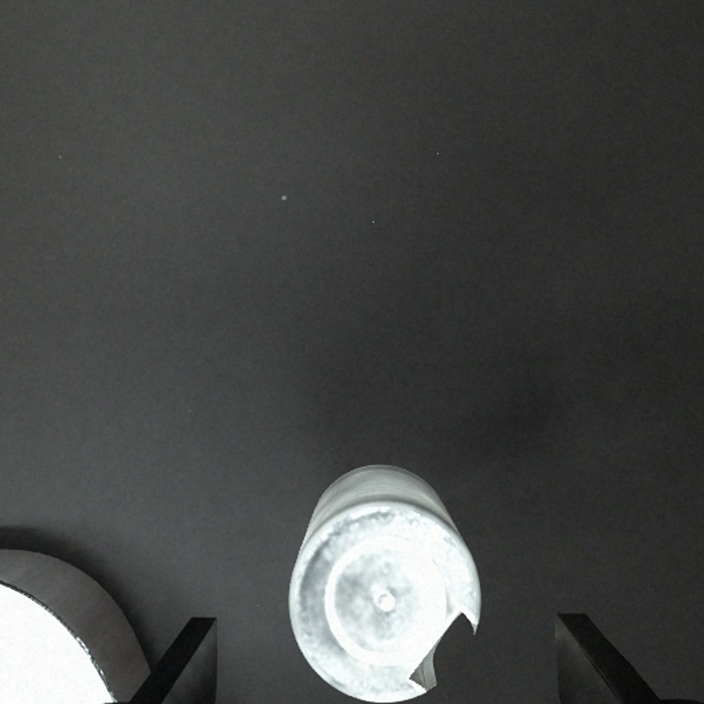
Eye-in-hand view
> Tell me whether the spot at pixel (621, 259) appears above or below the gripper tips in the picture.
above
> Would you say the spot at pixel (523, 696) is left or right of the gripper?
right
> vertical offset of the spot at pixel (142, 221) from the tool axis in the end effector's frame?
138 mm up
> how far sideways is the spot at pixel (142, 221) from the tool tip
105 mm left
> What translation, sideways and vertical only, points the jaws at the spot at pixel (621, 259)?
105 mm right / 122 mm up
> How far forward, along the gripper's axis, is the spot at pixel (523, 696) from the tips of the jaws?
57 mm
